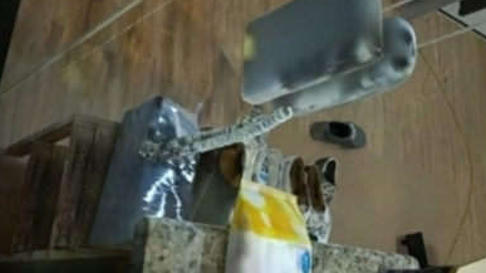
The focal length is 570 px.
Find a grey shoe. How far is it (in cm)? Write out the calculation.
Position in the image: (323, 135)
Endpoints: (337, 148), (339, 120)
Size in the image = sqrt((339 - 337)^2 + (148 - 120)^2) = 28 px
True size ≈ 11.0 cm
Distance = focal length * true size / size in the image = 570 * 11.0 / 28 = 223.9 cm
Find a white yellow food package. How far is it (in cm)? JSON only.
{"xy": [276, 262], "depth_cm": 80.8}
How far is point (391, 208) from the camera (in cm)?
243.5
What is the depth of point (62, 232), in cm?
107.8
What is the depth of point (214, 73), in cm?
199.9
